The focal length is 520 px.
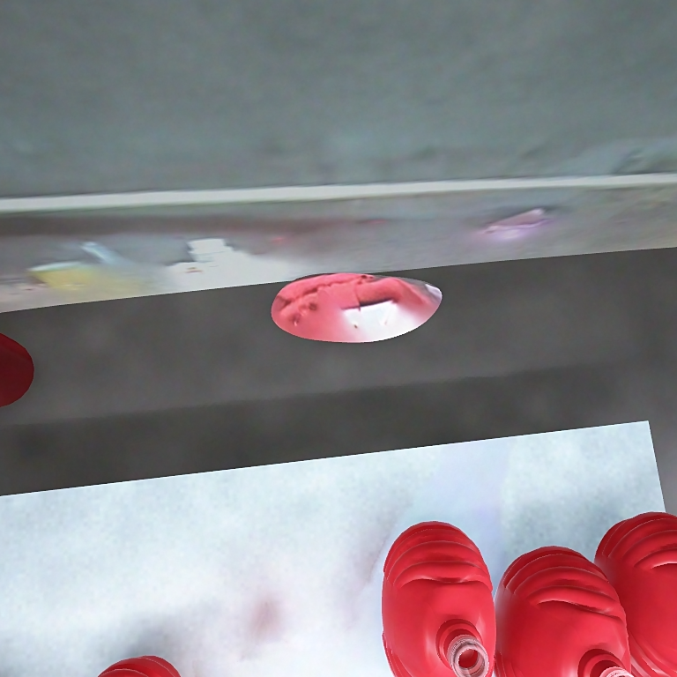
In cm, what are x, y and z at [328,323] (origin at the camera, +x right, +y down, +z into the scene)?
(-1.2, -1.8, 61.3)

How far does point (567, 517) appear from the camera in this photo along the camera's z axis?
495 mm

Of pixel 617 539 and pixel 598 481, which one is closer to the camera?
pixel 617 539

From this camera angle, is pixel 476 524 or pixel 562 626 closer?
pixel 562 626

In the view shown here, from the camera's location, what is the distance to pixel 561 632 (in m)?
0.368

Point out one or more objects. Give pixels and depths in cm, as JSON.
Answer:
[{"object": "bottle", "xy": [443, 590], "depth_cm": 36.7}]

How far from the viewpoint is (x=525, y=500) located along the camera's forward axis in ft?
1.632

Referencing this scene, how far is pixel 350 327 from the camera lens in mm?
614

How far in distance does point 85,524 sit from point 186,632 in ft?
0.446

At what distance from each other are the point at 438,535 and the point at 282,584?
0.161 metres

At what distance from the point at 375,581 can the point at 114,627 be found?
0.239m

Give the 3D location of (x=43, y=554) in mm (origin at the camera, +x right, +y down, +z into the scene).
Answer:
(-272, 199, 479)

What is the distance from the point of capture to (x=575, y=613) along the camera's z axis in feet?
1.216

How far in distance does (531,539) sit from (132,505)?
0.378 metres

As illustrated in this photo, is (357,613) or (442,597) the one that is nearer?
(442,597)

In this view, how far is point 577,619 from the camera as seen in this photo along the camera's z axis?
0.367 m

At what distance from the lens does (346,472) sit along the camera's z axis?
1.639 feet

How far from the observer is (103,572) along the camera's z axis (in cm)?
47.7
